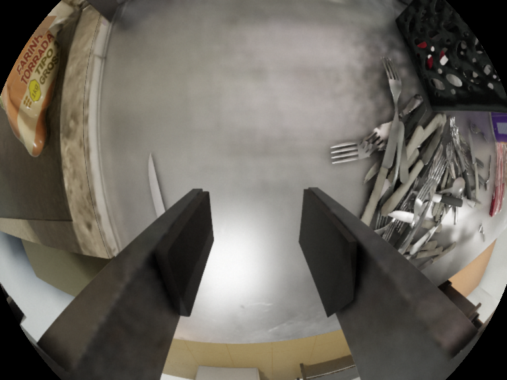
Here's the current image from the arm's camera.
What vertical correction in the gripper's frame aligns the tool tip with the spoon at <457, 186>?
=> It's 0.017 m down.
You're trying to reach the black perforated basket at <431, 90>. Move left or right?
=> Pretty sure it's right.
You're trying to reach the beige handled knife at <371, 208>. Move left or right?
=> Pretty sure it's right.
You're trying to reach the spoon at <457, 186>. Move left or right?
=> Pretty sure it's right.
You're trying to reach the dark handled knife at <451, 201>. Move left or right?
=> Pretty sure it's right.
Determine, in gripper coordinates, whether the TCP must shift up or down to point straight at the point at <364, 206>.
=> It's down.
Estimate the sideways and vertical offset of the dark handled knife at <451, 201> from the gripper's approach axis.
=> It's 0.359 m right and 0.046 m down.
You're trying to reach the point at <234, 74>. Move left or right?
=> Pretty sure it's left.
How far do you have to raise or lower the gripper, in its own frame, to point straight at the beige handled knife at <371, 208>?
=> It's 0.052 m down.
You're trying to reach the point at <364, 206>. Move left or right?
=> Pretty sure it's right.
